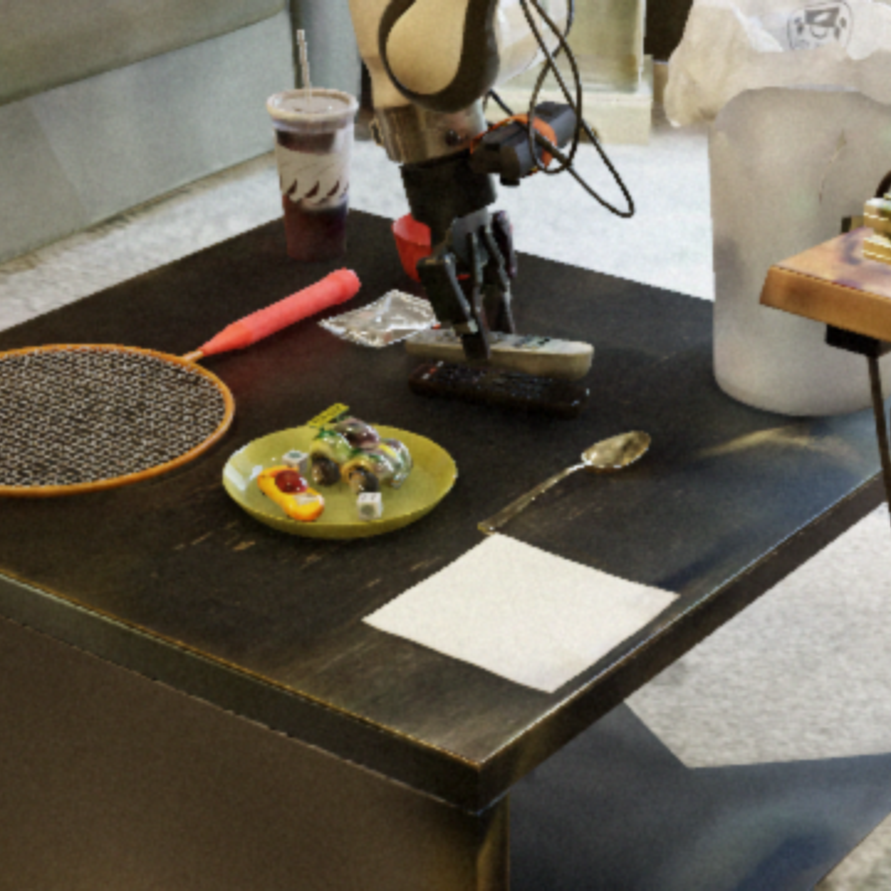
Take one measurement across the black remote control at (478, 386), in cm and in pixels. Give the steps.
Physical span: about 16.0 cm
Opposite edges: (408, 375), (588, 405)
Apparent span = sqrt((588 - 408)^2 + (405 - 375)^2) = 182 px
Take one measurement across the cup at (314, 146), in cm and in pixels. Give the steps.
Physical span: about 7.4 cm
Opposite edges: (275, 143), (351, 150)
Apparent span = sqrt((351 - 275)^2 + (150 - 143)^2) = 76 px
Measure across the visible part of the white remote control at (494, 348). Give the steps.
Physical span: about 16.6 cm
Opposite edges: (408, 336), (591, 363)
Apparent span = sqrt((591 - 408)^2 + (363 - 336)^2) = 185 px
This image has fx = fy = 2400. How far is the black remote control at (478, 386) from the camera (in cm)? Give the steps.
Distance from the camera = focal length * physical span / apparent span = 2400 * 16.0 / 182 = 211.0 cm
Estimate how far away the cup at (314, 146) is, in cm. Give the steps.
Distance from the camera = focal length * physical span / apparent span = 2400 * 7.4 / 76 = 233.7 cm
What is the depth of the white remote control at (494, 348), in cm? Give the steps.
Distance from the camera = focal length * physical span / apparent span = 2400 * 16.6 / 185 = 215.4 cm
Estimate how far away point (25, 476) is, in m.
1.942
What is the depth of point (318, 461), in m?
1.905
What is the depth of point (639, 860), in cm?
213.3
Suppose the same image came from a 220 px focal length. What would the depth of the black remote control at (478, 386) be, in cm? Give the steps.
Distance from the camera = focal length * physical span / apparent span = 220 * 16.0 / 182 = 19.3 cm
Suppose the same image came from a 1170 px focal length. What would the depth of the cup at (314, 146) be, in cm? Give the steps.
Distance from the camera = focal length * physical span / apparent span = 1170 * 7.4 / 76 = 113.9 cm
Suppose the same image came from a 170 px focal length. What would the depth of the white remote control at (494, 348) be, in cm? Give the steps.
Distance from the camera = focal length * physical span / apparent span = 170 * 16.6 / 185 = 15.3 cm
